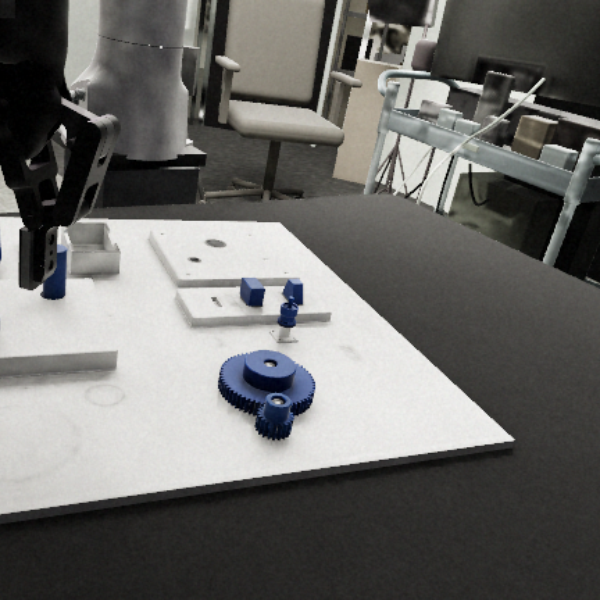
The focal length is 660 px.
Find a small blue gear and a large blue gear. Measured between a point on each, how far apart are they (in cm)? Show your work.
Small blue gear: pixel (282, 422), depth ≈ 37.9 cm
Large blue gear: pixel (240, 388), depth ≈ 40.5 cm
Offset in the image plane ≈ 2.9 cm
Depth offset = 40.5 - 37.9 = 2.6 cm
Straight-line distance = √(offset in the image plane² + depth offset²) = √(2.9² + 2.6²) = 3.9 cm
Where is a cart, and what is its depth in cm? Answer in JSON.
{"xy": [529, 221], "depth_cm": 160.0}
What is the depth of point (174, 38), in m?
0.827
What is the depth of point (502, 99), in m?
1.703
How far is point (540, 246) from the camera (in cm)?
167.8
